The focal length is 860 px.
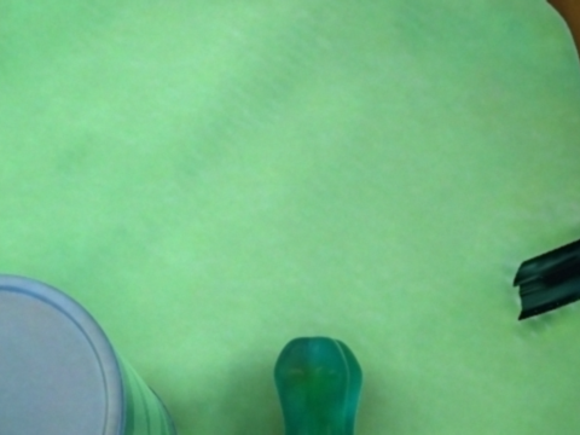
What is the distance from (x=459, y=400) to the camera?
185 mm

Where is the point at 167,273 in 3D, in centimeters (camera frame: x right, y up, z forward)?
(-2.8, -1.3, 19.8)

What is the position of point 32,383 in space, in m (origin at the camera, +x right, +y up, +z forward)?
(-0.038, -0.025, 0.128)

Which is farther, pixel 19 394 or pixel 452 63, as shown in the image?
pixel 452 63

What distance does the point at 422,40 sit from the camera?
0.221 meters

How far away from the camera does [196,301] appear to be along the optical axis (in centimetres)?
19.5

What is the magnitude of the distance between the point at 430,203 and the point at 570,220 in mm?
32

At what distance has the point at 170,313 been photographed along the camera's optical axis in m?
0.194

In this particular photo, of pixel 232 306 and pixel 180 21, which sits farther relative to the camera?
pixel 180 21

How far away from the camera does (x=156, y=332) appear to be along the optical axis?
0.632ft

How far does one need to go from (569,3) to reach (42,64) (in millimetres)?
137

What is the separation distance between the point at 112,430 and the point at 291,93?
0.114m

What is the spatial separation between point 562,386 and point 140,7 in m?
0.140

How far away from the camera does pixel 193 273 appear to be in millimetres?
198

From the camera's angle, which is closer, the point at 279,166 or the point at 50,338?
the point at 50,338

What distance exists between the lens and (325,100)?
21.5 centimetres

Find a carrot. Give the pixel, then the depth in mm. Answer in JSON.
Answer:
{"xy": [303, 365], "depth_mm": 161}

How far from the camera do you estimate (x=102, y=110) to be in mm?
215
